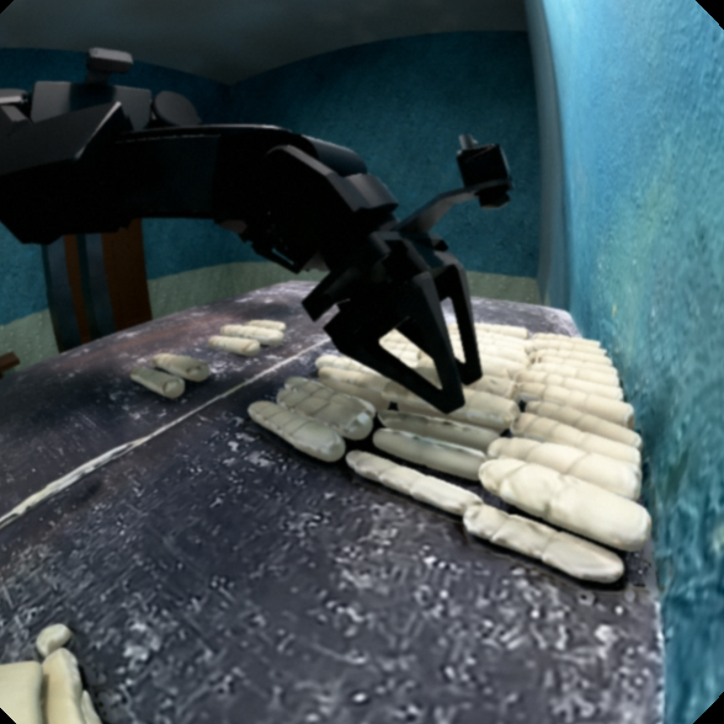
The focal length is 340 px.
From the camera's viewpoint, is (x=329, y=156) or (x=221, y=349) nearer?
(x=329, y=156)

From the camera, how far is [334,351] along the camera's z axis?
391 mm

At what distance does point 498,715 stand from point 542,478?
10.4 cm

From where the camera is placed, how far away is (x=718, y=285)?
96 mm

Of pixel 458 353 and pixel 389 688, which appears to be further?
pixel 458 353

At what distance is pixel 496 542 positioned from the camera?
0.447ft

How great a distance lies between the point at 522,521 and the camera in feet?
0.452

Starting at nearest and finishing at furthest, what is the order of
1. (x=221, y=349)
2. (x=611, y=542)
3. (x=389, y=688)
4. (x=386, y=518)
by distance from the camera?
1. (x=389, y=688)
2. (x=611, y=542)
3. (x=386, y=518)
4. (x=221, y=349)

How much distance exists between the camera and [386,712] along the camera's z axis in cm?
7.2

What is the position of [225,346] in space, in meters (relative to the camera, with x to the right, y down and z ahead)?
(-0.162, -0.018, 0.385)

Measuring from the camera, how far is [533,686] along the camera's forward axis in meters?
0.072

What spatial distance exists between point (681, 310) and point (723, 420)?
0.271 feet

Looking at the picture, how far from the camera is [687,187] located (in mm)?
114

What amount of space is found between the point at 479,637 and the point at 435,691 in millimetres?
29

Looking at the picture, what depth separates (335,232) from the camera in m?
0.181

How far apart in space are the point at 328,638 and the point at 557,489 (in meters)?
0.115

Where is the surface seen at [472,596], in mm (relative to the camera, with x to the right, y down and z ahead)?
(47, 100, 117)
